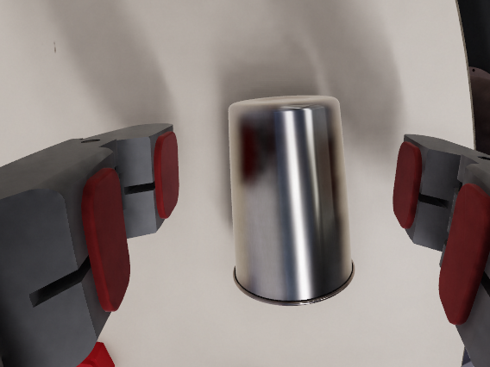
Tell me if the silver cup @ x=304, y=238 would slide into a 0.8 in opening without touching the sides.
no
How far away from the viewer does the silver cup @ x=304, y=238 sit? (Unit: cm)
13.8
